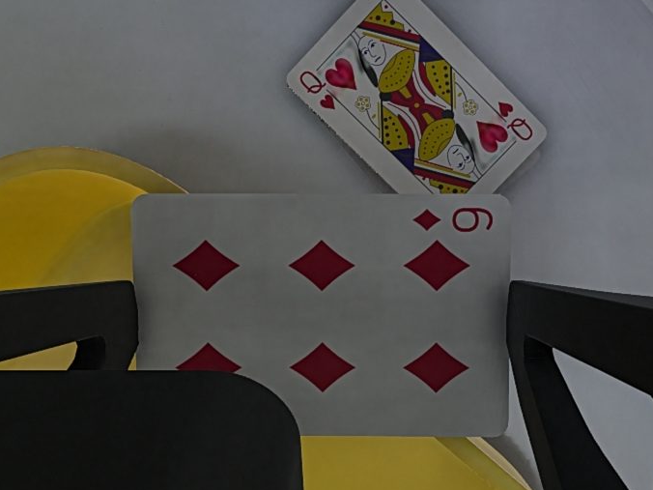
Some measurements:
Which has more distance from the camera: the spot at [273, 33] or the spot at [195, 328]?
The spot at [273, 33].
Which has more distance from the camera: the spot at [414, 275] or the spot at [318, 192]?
The spot at [318, 192].
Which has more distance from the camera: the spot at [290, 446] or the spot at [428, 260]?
The spot at [428, 260].
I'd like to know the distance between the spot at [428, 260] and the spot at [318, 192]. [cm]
9.2 cm.
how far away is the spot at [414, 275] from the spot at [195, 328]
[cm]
5.0 cm.
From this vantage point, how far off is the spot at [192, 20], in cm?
20.3 cm.
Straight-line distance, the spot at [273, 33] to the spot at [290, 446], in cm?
18.8 cm.
